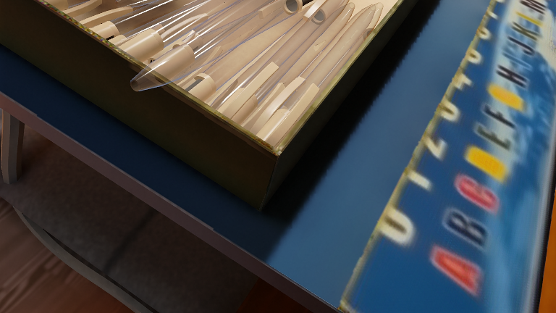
Judging by eye, the empty pen barrel at (290, 48) is 19.6 cm from the camera.
The distance from the camera to the surface at (107, 54) comes out to 15.6 cm.
Out of the surface at (208, 306) and the surface at (230, 145), the one further from the camera is the surface at (208, 306).
